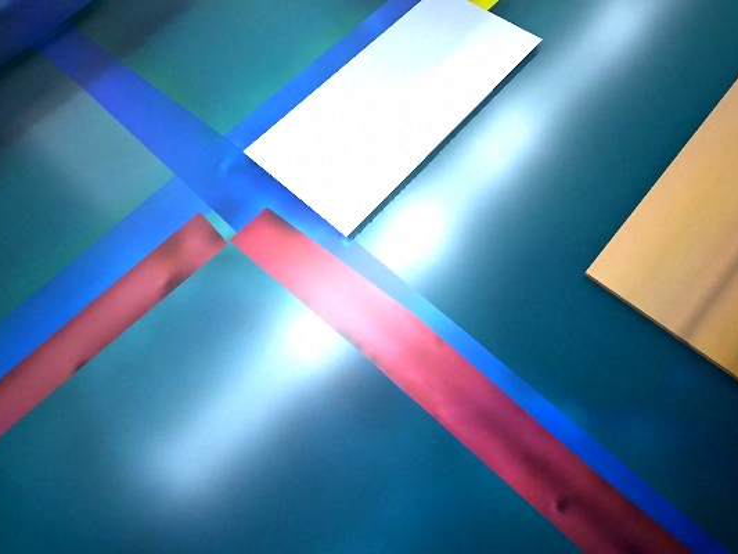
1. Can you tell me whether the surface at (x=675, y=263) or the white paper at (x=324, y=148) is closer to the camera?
The surface at (x=675, y=263)
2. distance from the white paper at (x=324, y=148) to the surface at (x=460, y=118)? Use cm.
4.6 centimeters
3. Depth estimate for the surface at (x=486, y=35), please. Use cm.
17.4 centimeters
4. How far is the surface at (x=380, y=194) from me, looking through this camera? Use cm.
15.4 centimeters
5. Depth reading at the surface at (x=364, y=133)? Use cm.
16.4 centimeters
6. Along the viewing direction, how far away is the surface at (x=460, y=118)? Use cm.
16.1 centimeters
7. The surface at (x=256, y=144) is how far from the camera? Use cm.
16.8 centimeters
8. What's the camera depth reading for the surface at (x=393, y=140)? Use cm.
16.1 centimeters
